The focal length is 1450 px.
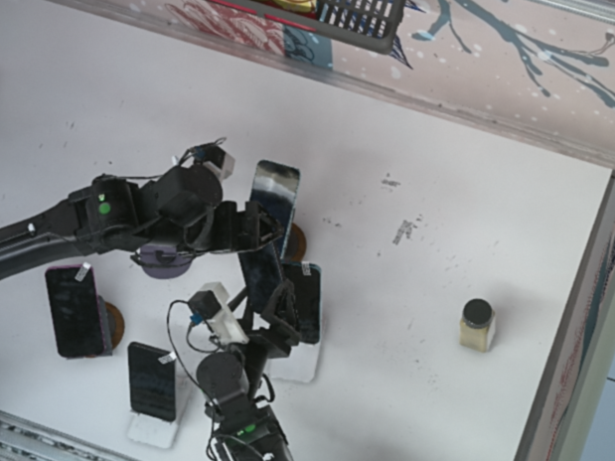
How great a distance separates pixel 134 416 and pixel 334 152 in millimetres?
537

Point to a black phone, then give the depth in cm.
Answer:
(158, 373), 208.9 cm

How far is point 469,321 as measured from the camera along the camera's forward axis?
2.114m

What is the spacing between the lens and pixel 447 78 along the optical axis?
2.370 meters

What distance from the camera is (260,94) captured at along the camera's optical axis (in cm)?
243.5

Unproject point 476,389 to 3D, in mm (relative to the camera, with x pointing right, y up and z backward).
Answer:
(254, -241, -2174)

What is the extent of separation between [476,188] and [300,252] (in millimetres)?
302

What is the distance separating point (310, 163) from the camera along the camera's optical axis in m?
2.369

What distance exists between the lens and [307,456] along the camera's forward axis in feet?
7.066

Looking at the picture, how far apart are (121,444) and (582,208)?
805 millimetres

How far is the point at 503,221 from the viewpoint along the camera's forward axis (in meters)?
2.293

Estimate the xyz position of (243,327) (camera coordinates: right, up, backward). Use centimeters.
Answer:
(-8.6, -13.1, -197.3)

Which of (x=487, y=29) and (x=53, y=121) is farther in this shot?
(x=53, y=121)

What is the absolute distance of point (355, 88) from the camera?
2.449 m

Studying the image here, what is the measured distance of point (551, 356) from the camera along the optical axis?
2.233 metres

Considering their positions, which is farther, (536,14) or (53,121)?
(53,121)

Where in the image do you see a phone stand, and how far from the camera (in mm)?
(112, 319), 2270 mm

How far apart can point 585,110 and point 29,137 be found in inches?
35.81
